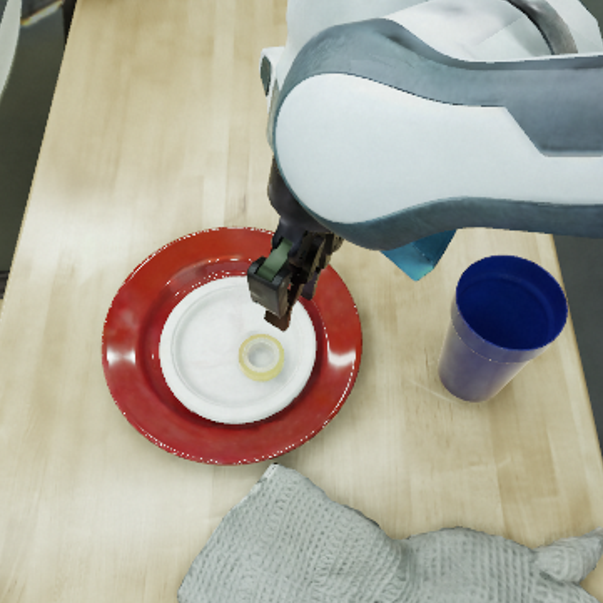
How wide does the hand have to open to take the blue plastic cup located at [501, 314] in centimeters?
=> 8.5 centimetres
